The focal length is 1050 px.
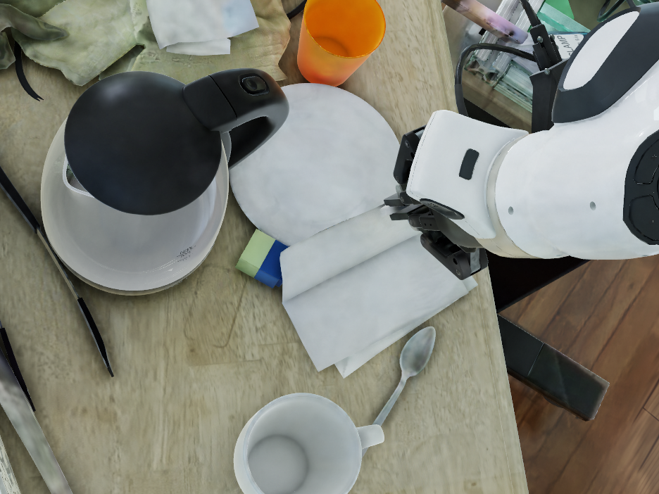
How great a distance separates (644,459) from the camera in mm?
2001

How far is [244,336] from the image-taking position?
94.2 cm

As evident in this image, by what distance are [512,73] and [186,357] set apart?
47.7cm

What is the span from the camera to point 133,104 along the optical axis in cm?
76.2

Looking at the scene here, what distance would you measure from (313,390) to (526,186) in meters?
0.345

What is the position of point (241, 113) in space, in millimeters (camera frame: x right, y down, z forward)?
(-67, -101, 798)

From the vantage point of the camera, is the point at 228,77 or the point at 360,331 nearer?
the point at 228,77

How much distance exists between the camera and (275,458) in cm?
91.1

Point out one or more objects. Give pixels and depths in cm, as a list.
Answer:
- white cup (323, 444): 89.4 cm
- orange cup (353, 14): 100.8 cm
- glass electric kettle (127, 176): 75.0 cm

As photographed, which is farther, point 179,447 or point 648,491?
point 648,491

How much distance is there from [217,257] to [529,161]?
36.5 centimetres

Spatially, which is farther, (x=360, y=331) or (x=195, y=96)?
(x=360, y=331)

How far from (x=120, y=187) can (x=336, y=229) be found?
236 mm

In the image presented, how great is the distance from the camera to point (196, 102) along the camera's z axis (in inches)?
30.77

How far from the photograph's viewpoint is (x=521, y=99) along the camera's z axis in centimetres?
115.3

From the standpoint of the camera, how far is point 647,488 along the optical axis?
1986 millimetres

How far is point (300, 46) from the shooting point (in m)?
0.992

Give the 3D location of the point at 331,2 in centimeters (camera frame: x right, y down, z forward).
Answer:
(0.2, -23.3, 99.7)
